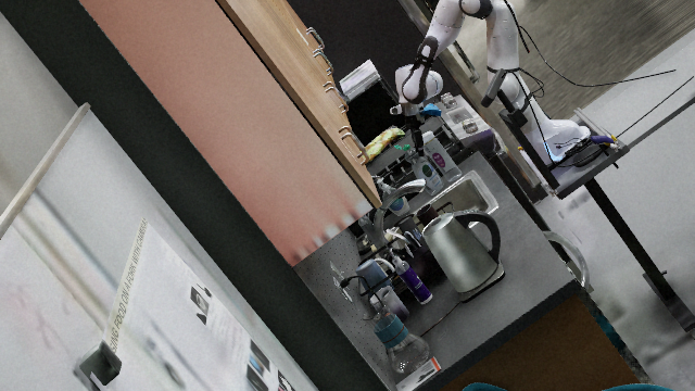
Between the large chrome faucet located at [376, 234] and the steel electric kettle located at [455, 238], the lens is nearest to the steel electric kettle.
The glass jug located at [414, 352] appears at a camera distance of 367 cm.
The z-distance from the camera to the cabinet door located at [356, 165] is 353 cm.
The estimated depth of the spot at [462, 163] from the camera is 509 cm.
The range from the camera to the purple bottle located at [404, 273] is 405 cm.
